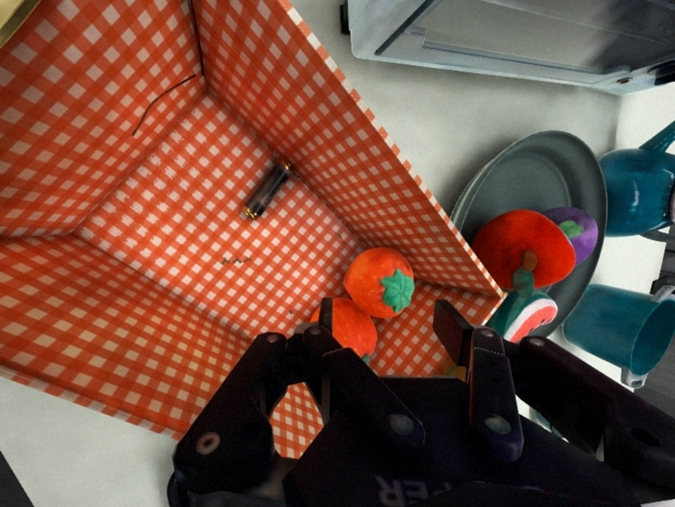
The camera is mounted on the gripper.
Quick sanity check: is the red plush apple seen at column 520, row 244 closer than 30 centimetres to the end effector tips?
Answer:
yes
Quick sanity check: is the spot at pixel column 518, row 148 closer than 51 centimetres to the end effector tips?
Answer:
yes
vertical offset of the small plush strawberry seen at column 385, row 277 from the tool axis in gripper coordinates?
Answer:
up: 1.2 centimetres
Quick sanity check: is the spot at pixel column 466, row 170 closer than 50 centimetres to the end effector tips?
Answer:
yes
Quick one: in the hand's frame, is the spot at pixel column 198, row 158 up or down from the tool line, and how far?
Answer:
up: 9.5 centimetres
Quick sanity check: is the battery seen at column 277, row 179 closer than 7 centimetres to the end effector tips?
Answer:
no
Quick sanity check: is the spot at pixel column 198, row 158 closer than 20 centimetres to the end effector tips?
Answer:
yes
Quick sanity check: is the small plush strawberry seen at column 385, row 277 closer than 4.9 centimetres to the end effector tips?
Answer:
yes
